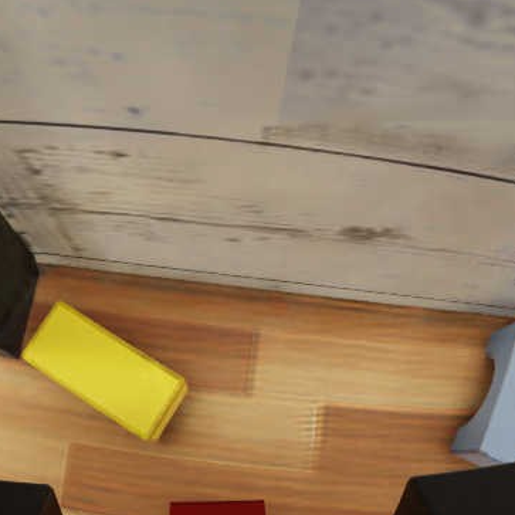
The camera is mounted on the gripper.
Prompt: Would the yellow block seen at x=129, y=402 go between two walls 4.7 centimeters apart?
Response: yes

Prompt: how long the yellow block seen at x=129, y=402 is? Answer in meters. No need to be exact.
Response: approx. 0.06 meters

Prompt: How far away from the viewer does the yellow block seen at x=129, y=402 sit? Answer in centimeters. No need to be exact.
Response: approx. 20 centimeters

